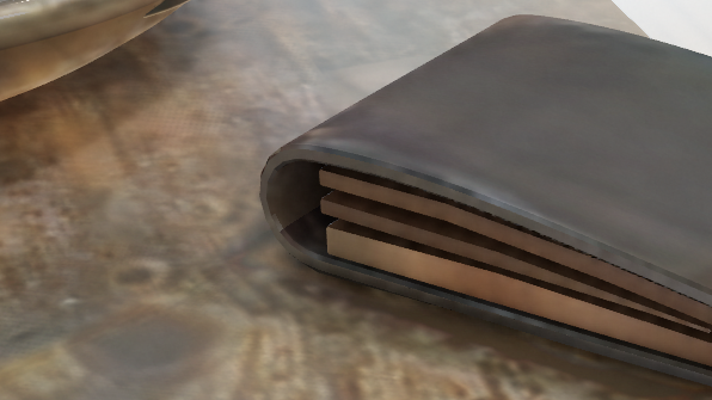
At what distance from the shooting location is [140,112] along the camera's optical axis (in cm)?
61.0

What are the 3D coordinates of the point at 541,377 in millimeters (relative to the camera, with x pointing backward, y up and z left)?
(-501, -30, -31)

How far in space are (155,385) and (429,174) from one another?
5.9 cm

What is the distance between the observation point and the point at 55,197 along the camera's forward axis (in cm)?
57.4

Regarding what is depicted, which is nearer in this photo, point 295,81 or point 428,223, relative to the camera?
point 428,223

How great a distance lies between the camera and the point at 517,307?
0.516 m

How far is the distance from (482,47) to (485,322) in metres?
0.071

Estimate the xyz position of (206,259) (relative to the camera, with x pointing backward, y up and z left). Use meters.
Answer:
(-0.547, -0.011, 0.027)

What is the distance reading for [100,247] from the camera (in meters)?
0.553

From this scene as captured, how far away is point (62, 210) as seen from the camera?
1.866 feet

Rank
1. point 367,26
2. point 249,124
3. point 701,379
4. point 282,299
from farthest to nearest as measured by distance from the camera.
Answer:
point 367,26 → point 249,124 → point 282,299 → point 701,379

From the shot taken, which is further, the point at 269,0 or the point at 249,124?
the point at 269,0

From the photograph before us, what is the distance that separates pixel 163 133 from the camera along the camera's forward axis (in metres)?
0.600

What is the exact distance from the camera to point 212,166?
585mm

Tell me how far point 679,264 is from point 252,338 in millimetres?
76

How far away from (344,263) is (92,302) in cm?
4.5

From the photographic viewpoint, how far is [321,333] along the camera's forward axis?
0.519 m

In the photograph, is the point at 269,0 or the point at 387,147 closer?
the point at 387,147

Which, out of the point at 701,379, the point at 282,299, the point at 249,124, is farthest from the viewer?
the point at 249,124

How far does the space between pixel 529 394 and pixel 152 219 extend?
0.099 metres

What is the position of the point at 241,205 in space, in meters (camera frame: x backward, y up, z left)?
(-0.567, -0.001, 0.021)

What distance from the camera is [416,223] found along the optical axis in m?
0.525

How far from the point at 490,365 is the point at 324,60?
142 millimetres
